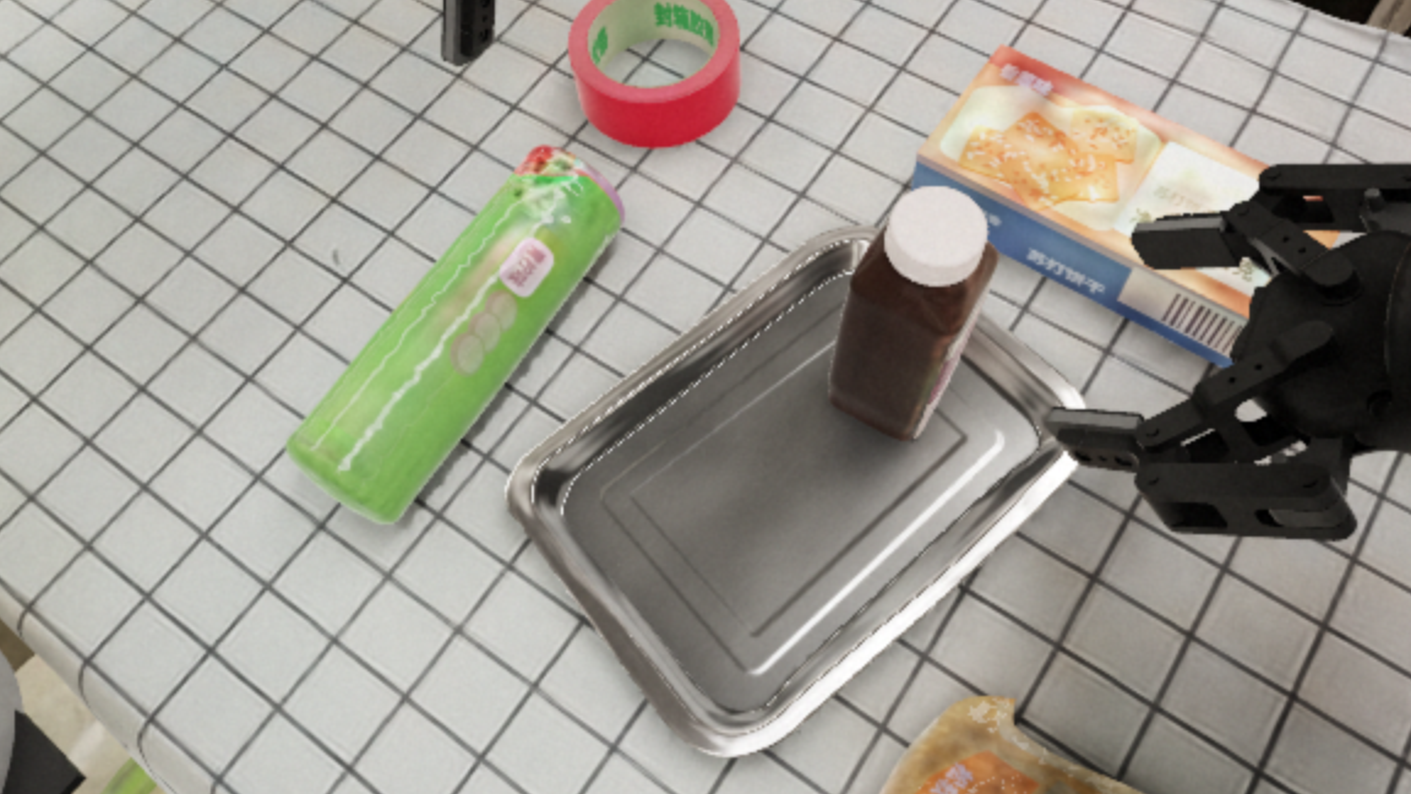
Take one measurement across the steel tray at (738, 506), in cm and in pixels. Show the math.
Real size ≈ 18.7 cm
Edge pixels: (689, 328), (921, 618)
Size in pixels = √((921 − 689)² + (618 − 328)²) = 371 px
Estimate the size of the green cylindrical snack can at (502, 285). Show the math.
Real size ≈ 21.2 cm
Edge pixels: (330, 494), (597, 170)
Size in pixels = √((597 − 330)² + (494 − 170)²) = 420 px
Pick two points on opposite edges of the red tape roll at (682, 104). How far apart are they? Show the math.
Real size ≈ 9.9 cm
Edge pixels: (571, 66), (739, 57)
Size in pixels = √((739 − 571)² + (66 − 57)²) = 168 px
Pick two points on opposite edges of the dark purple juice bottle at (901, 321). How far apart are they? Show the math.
Real size ≈ 5.6 cm
Edge pixels: (845, 297), (962, 349)
Size in pixels = √((962 − 845)² + (349 − 297)²) = 128 px
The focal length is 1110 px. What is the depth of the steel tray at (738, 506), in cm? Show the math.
Distance from the camera = focal length × real size / size in pixels = 1110 × 18.7 / 371 = 55.9 cm
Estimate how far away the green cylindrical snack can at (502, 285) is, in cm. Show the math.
Distance from the camera = focal length × real size / size in pixels = 1110 × 21.2 / 420 = 56.0 cm
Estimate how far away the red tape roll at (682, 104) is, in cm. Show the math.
Distance from the camera = focal length × real size / size in pixels = 1110 × 9.9 / 168 = 65.4 cm
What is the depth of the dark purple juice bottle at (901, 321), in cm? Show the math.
Distance from the camera = focal length × real size / size in pixels = 1110 × 5.6 / 128 = 48.6 cm
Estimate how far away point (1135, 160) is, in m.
0.59
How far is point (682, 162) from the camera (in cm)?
67.3
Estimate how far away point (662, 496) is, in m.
0.56
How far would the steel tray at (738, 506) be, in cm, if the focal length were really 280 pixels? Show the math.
Distance from the camera = focal length × real size / size in pixels = 280 × 18.7 / 371 = 14.1 cm
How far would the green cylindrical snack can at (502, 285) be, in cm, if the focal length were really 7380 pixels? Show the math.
Distance from the camera = focal length × real size / size in pixels = 7380 × 21.2 / 420 = 372.5 cm
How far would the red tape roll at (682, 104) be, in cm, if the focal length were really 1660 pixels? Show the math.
Distance from the camera = focal length × real size / size in pixels = 1660 × 9.9 / 168 = 97.8 cm
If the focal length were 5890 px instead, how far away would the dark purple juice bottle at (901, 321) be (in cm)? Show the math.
Distance from the camera = focal length × real size / size in pixels = 5890 × 5.6 / 128 = 257.7 cm
